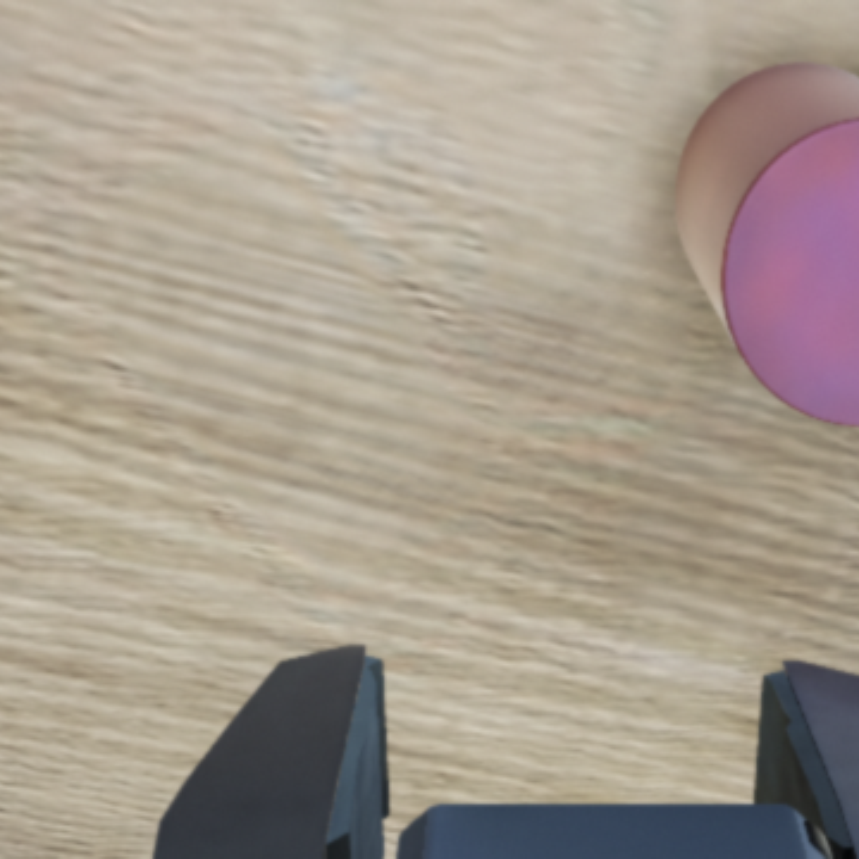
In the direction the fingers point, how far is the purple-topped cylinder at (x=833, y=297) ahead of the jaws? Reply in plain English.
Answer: Close to 33 mm.
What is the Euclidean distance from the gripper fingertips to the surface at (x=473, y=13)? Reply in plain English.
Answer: I'd put it at 101 mm.
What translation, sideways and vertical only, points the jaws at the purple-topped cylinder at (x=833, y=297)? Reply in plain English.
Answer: Approximately 33 mm to the right and 42 mm up.
